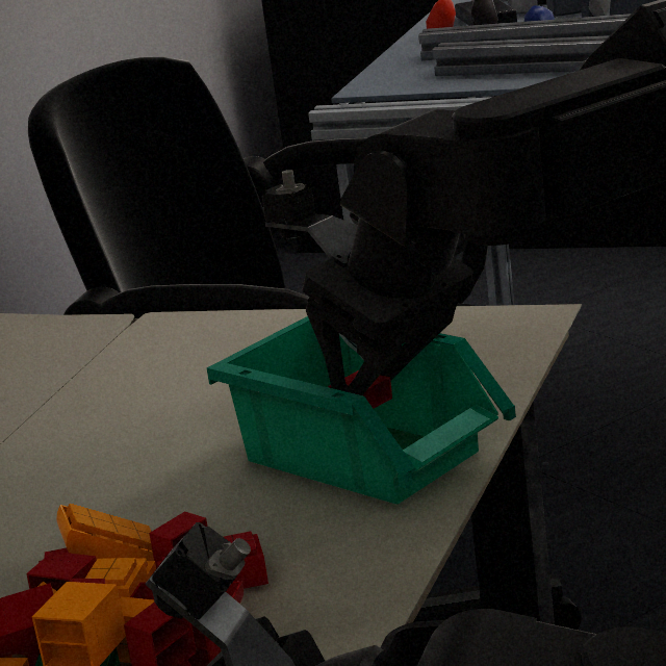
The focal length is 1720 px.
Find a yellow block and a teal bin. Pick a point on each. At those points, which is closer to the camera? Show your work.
Yellow block: pixel (85, 625), depth: about 90.9 cm
Teal bin: pixel (416, 421), depth: about 121.1 cm
Compare the depths: 90.9 < 121.1
Closer: yellow block
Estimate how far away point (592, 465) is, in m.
2.86
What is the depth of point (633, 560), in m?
2.55
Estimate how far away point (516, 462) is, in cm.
138.1
